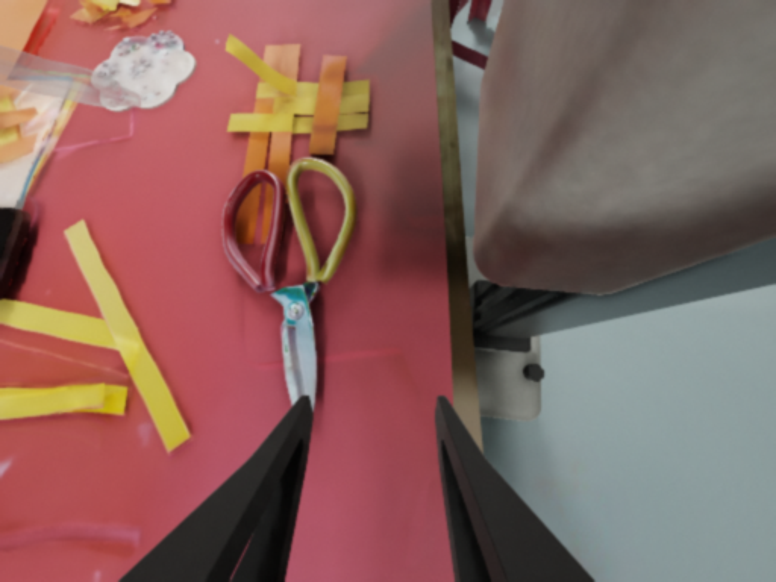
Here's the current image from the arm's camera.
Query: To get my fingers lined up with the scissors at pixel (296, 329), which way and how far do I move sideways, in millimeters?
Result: left: 60 millimeters
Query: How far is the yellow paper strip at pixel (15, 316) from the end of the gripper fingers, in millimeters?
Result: 316 millimeters
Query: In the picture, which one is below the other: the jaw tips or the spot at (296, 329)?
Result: the jaw tips
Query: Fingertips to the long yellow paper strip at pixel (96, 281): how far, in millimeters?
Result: 265 millimeters
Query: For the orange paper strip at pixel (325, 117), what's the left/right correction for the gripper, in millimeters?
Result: left: 51 millimeters
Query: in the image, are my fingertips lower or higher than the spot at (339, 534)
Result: higher
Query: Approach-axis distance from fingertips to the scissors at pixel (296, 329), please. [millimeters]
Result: 84 millimeters
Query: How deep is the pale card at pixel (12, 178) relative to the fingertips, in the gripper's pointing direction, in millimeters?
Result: 204 millimeters
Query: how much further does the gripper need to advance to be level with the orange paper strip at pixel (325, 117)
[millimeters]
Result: 231 millimeters
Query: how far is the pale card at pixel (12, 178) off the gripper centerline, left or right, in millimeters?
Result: left: 336 millimeters
